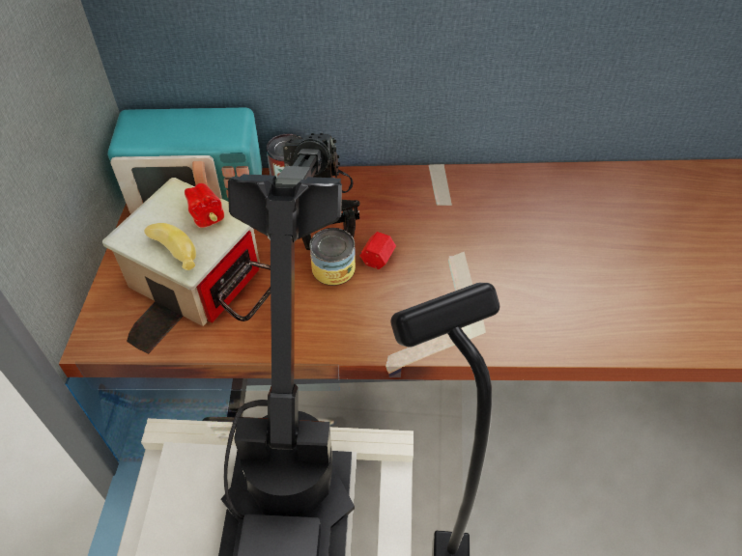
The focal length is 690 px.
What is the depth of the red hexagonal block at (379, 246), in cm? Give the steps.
Real span ≈ 5.5 cm
Edges: (368, 266), (387, 234)
Apparent span = √((387 - 368)² + (266 - 234)²) = 37 px
Distance = focal length · real span / apparent span = 690 · 5.5 / 37 = 102.6 cm
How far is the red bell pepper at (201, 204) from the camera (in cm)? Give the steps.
Real span ≈ 4.5 cm
Edges: (188, 210), (219, 198)
Apparent span = √((219 - 188)² + (210 - 198)²) = 33 px
Distance = focal length · real span / apparent span = 690 · 4.5 / 33 = 94.1 cm
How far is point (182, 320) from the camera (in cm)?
98.2
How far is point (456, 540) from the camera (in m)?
0.720
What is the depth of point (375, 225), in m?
1.100
